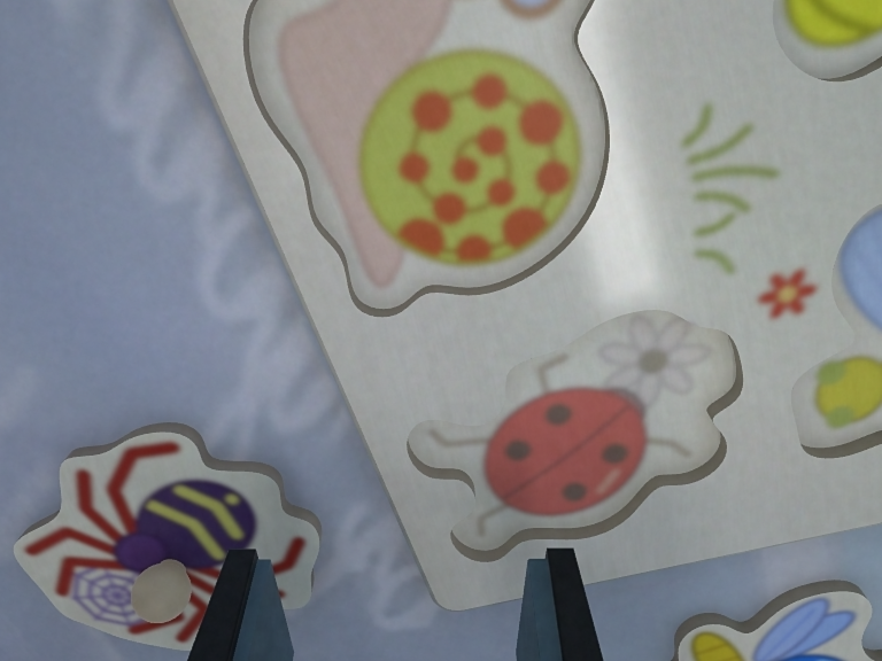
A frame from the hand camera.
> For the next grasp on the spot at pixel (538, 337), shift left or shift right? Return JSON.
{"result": "right"}
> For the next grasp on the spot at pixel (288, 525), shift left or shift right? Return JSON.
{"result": "left"}
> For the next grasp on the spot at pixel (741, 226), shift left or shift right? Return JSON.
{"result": "right"}
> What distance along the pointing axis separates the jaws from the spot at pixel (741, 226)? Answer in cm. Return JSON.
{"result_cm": 3.7}
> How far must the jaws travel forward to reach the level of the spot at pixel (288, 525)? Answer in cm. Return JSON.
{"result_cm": 2.9}
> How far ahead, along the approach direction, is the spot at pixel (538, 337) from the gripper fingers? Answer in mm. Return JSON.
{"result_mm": 33}
